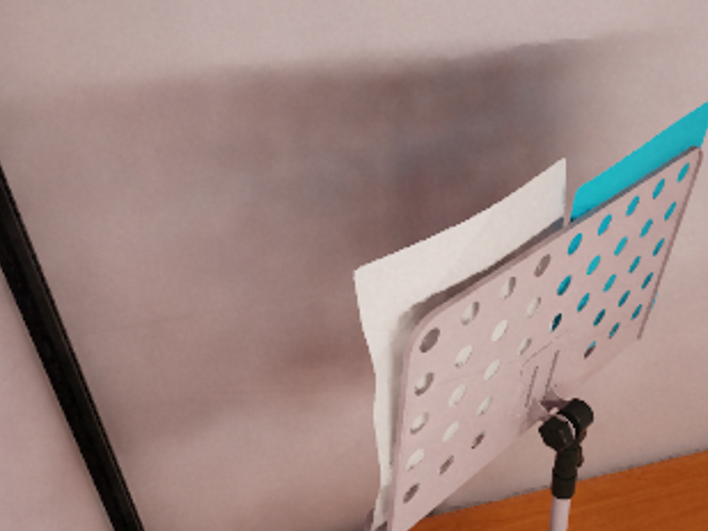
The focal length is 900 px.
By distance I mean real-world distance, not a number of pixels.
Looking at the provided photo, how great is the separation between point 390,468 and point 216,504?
2.190ft

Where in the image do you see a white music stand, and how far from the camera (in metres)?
(532, 397), 0.800 metres

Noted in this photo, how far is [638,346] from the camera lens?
1.267 meters

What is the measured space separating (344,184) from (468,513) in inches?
24.38

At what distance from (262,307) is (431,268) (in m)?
0.518

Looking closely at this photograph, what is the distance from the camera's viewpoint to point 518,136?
3.362 feet

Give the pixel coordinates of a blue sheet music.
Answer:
(679, 131)

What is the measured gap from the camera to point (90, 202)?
98.1cm

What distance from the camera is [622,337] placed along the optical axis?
0.919 metres

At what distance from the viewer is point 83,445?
3.721ft

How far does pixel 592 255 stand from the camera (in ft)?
2.448

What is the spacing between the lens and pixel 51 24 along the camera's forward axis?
2.865ft

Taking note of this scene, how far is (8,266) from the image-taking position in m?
0.974

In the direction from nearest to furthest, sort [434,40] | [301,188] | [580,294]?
[580,294] < [434,40] < [301,188]

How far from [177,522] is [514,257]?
81.8cm

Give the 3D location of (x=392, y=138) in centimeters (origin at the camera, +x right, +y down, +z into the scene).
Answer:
(4.5, -13.7, 99.9)

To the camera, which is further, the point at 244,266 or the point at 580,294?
the point at 244,266

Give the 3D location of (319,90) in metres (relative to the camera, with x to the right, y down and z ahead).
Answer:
(-0.032, -0.177, 0.952)
